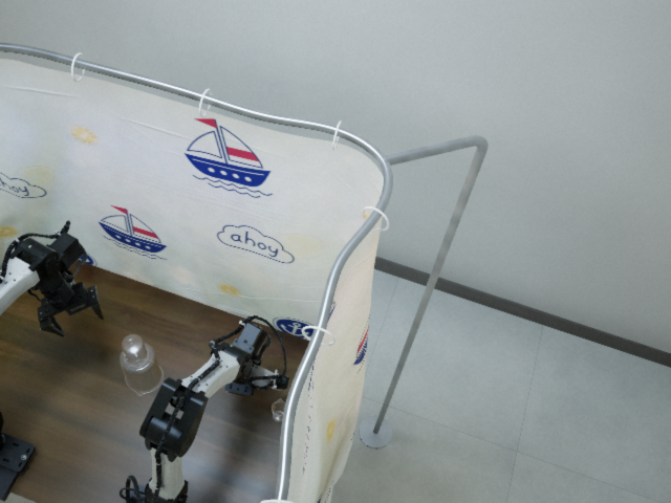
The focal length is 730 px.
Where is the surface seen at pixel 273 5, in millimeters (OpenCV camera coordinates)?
(-176, -692, 2057)

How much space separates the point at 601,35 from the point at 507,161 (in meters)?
0.536

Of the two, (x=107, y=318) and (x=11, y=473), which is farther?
(x=107, y=318)

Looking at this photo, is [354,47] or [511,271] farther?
[511,271]

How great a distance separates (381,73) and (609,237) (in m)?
0.923

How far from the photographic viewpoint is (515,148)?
2189 millimetres

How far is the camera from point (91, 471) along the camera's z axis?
174.6 cm

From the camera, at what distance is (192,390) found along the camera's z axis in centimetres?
141.8

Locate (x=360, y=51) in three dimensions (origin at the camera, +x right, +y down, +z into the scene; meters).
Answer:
(0.070, -0.571, 2.087)

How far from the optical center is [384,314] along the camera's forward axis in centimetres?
286.7

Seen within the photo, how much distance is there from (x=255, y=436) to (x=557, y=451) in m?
1.307

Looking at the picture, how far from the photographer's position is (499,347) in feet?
9.281

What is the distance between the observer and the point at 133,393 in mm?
1856

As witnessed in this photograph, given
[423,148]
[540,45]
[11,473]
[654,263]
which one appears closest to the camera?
[423,148]

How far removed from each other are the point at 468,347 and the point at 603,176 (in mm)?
928

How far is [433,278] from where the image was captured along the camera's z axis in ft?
5.460

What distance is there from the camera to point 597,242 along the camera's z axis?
2.409m

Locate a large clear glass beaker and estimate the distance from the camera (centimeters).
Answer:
[149,381], 182.1 centimeters
